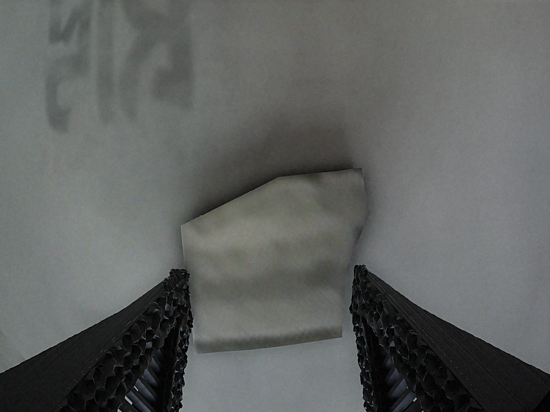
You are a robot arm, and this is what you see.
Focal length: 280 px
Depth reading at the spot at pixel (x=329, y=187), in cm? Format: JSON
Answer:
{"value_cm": 9.4}
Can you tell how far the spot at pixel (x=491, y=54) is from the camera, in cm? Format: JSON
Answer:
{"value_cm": 9.2}
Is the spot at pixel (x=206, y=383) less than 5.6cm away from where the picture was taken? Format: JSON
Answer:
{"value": false}
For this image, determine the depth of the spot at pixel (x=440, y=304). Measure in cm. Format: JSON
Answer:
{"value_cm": 11.4}
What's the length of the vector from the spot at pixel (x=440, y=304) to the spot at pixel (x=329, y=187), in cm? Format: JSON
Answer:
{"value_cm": 8.4}
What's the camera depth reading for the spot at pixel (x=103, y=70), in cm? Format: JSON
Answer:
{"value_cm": 9.7}
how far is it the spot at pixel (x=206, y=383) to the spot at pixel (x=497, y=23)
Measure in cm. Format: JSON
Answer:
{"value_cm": 22.5}
